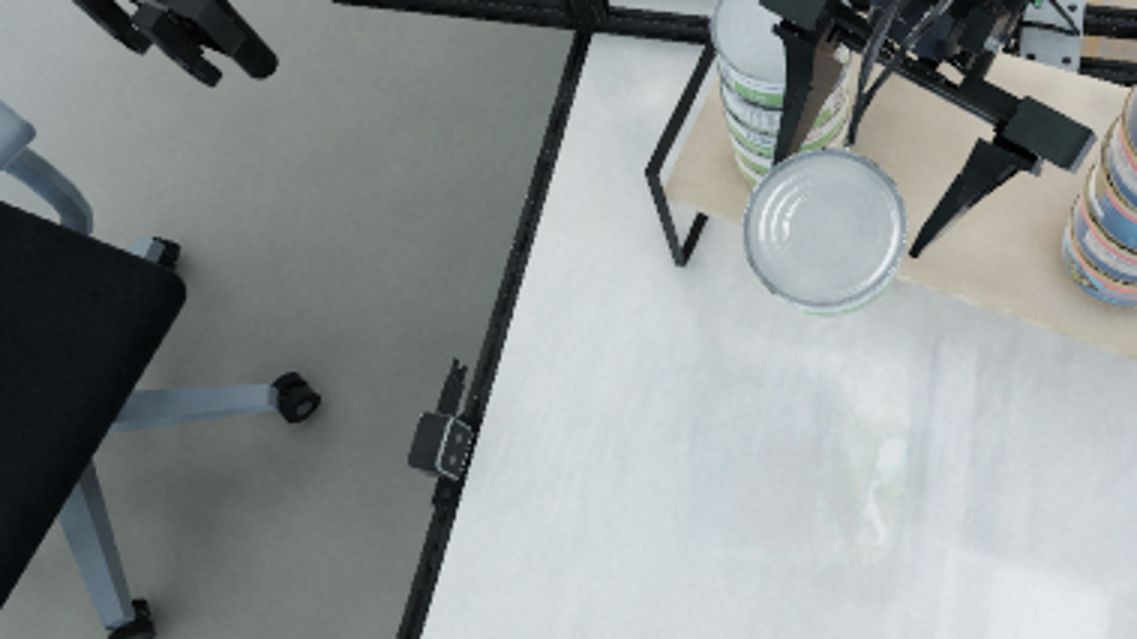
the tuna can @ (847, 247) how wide 8.8 centimeters
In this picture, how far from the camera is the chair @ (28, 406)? 130.1 centimeters
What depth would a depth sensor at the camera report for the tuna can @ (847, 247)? 54.3 centimeters
